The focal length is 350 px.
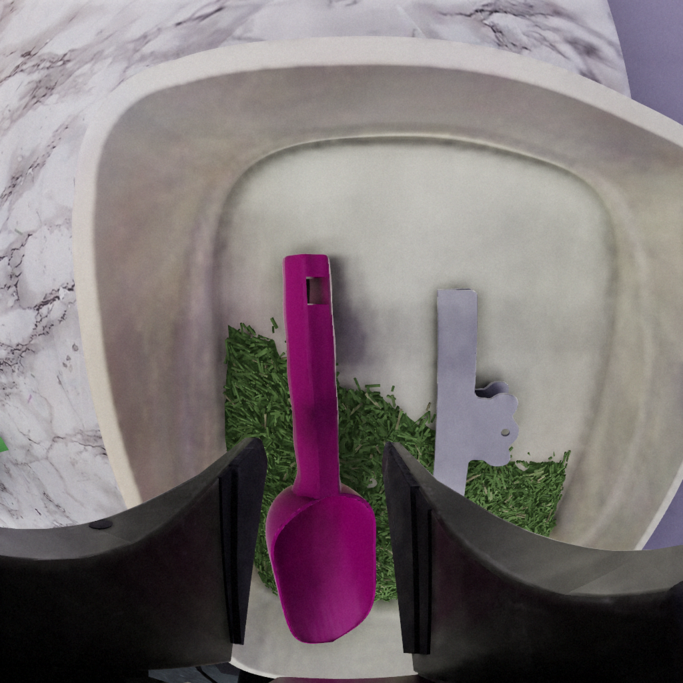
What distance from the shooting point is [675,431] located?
12.4cm

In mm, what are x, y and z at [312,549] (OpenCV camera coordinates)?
(-18, 129, 192)

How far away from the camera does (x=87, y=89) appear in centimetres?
13.9

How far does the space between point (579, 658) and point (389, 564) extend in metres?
0.238

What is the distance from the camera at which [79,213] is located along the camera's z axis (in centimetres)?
8.6

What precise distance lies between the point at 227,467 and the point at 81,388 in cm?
18.3

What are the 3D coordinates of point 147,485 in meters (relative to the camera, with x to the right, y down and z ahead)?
(-0.081, 0.060, 0.123)

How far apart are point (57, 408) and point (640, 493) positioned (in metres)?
0.399

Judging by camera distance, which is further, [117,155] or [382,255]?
[382,255]

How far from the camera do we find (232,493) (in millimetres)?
89

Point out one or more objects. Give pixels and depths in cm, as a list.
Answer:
- grey bag clip (484, 416): 17.3 cm
- purple scoop (329, 577): 18.7 cm

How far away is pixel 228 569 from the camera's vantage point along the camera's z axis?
0.080m

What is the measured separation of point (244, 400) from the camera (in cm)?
18.9

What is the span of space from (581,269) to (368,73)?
0.162m

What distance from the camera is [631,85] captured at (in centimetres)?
14.8

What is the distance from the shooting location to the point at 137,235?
108mm

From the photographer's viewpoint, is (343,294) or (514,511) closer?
(343,294)
